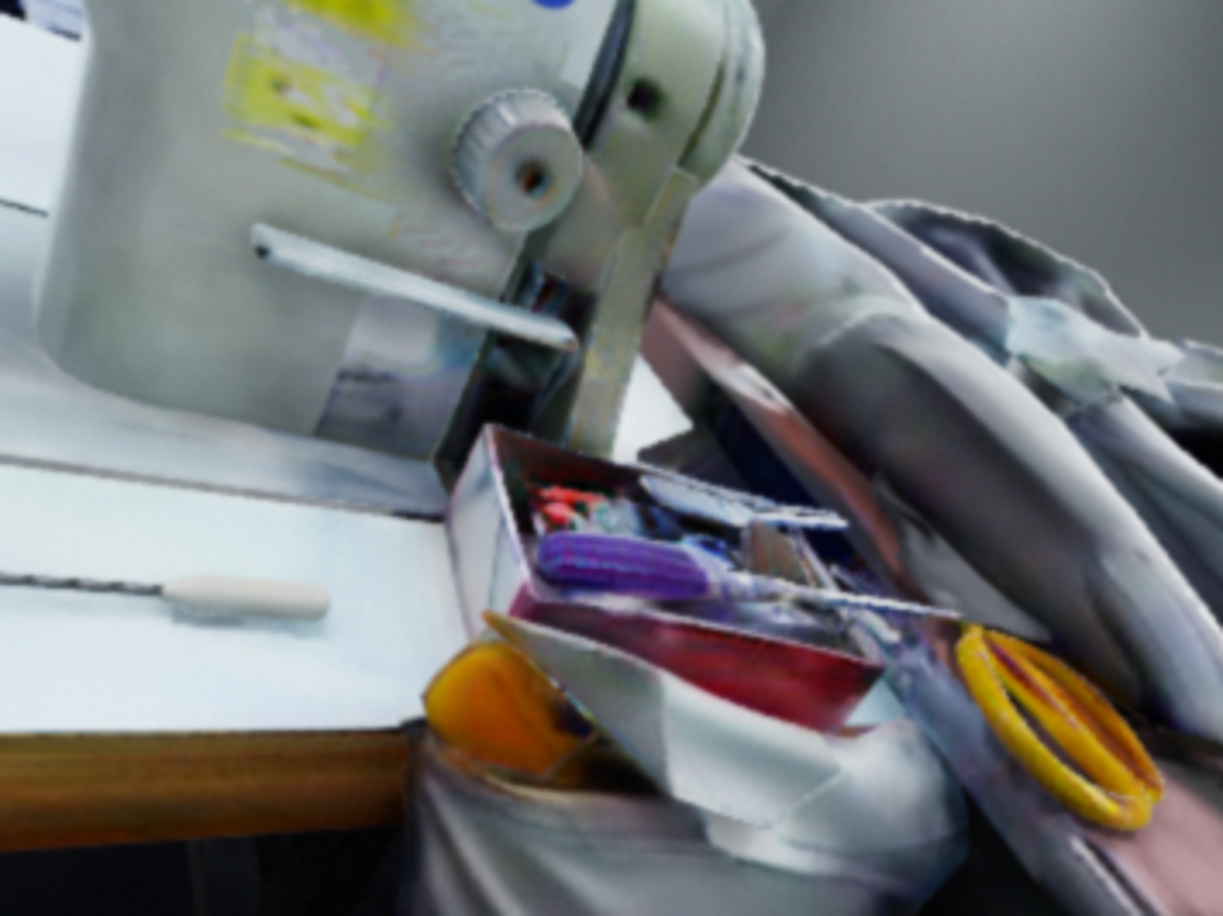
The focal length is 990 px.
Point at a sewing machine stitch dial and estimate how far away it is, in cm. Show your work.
Position in the image: (494, 146)
Edges: (472, 206), (564, 114)
Size in pixels = sqrt((564 - 472)**2 + (206 - 114)**2) = 130 px
True size ~ 4.3 cm
Depth = focal length * true size / size in pixels = 990 * 4.3 / 130 = 32.7 cm
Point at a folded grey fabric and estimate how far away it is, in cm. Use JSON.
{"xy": [952, 476], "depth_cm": 50.6}
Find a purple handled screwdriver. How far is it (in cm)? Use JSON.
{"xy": [608, 563], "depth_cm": 32.0}
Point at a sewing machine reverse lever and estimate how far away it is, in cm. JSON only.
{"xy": [521, 304], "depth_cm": 38.0}
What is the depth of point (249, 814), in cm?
27.8
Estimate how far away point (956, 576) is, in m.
0.489
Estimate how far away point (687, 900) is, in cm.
34.1
